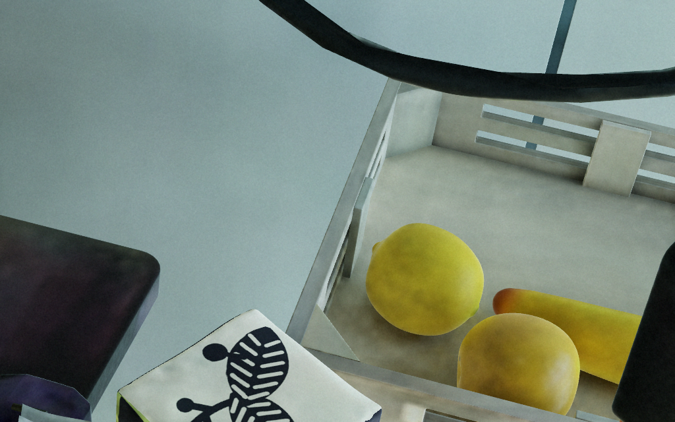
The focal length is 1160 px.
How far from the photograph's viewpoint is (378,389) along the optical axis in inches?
20.65

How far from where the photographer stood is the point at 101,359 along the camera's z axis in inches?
25.29

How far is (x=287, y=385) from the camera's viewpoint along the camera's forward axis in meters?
0.473

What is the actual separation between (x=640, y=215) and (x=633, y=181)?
0.023 m

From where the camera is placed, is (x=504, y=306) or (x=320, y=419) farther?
(x=504, y=306)

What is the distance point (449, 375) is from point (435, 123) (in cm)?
21.4

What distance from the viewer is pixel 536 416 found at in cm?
51.7

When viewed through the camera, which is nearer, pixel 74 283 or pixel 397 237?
pixel 397 237

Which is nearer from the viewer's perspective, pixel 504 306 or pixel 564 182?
pixel 504 306

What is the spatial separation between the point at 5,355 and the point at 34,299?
0.048m

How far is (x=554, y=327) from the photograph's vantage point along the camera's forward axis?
0.561 meters

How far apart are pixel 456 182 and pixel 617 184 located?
105mm

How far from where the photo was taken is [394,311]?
60.0 centimetres

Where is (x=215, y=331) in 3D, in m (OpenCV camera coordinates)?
(-0.052, 0.051, 0.493)

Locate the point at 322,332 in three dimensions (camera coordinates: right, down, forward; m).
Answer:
(-0.007, 0.057, 0.542)

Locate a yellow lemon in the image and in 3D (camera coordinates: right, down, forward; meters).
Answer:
(440, 271), at (0.052, 0.031, 0.589)

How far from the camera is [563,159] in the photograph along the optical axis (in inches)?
29.87

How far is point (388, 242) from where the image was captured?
0.606 metres
